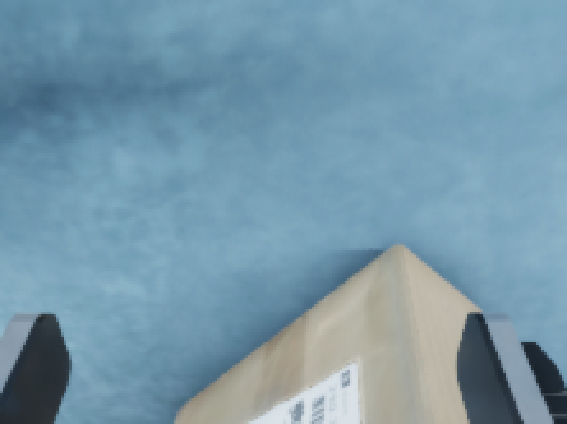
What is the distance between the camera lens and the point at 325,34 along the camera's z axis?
0.768 ft

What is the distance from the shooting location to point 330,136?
26.9cm

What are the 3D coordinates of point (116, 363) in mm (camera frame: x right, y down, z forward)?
(-114, 98, 394)

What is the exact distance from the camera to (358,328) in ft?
0.983

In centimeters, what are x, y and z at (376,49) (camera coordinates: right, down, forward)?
(4.3, -7.6, 23.8)

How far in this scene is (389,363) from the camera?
26.7 centimetres

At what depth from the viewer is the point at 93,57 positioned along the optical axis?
246 millimetres

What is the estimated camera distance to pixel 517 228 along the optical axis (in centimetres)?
30.3

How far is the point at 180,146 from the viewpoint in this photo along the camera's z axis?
0.909ft

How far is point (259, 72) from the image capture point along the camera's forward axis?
0.248 metres

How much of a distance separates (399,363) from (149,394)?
0.221m

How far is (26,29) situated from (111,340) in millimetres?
217

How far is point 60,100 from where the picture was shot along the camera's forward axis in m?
0.262

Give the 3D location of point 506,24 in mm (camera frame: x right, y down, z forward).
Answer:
(99, -84, 228)
